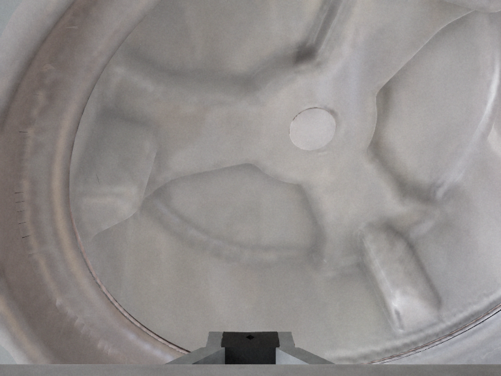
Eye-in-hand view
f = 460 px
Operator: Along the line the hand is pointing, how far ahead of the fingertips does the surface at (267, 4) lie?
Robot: About 6.9 cm along the axis.
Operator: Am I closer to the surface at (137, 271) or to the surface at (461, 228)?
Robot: The nearer one: the surface at (137, 271).
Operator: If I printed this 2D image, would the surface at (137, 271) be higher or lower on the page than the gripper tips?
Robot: The surface at (137, 271) is higher in the 2D image.
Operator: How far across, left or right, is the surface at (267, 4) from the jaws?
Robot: Roughly 0.8 cm right for the surface at (267, 4).
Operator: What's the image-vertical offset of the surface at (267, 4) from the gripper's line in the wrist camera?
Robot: You need 14.5 cm up.
